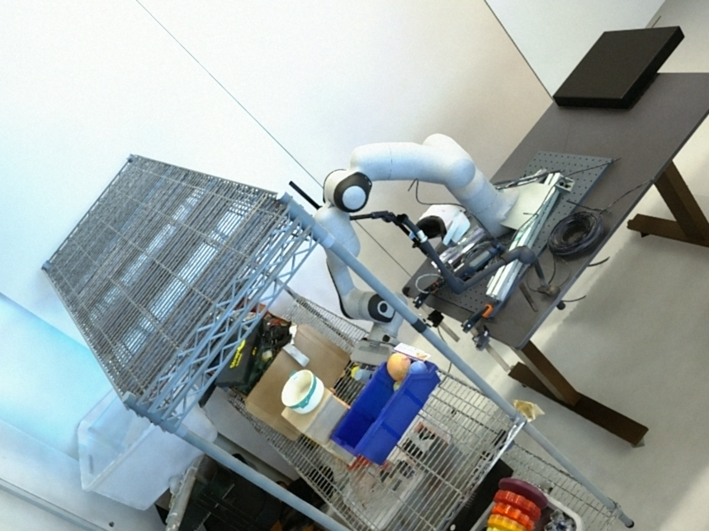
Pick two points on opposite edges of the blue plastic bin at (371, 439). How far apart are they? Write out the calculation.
Real span ~ 28.6 cm
Edge pixels: (353, 455), (410, 373)
Span in pixels = sqrt((410 - 353)**2 + (455 - 373)**2) = 100 px
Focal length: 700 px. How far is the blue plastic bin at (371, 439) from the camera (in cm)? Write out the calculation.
Distance = focal length * real span / span in pixels = 700 * 28.6 / 100 = 200.2 cm
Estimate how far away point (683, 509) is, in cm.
212.7
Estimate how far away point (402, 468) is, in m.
2.528
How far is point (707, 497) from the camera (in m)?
2.099
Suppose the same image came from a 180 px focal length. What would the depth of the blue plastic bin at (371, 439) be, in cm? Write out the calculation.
Distance = focal length * real span / span in pixels = 180 * 28.6 / 100 = 51.5 cm
